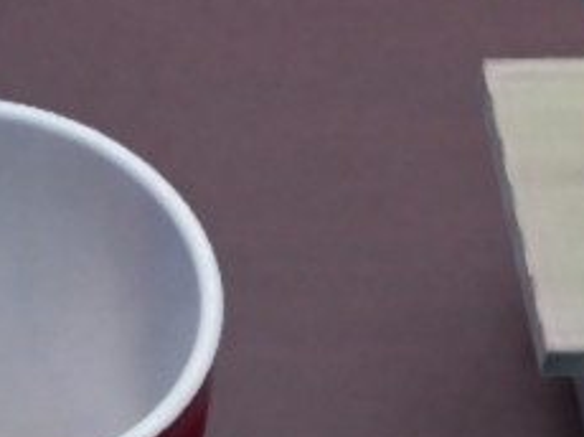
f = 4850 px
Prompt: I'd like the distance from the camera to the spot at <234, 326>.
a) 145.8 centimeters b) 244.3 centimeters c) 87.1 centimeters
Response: c)

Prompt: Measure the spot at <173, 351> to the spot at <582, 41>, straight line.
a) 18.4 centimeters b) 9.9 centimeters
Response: a)

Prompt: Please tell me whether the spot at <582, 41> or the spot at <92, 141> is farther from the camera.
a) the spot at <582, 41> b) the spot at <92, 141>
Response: a)

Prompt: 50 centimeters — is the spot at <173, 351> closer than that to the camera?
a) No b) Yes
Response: a)

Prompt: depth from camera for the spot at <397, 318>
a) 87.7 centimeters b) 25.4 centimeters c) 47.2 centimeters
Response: a)

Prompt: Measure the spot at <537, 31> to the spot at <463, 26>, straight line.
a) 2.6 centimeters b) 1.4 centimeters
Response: b)

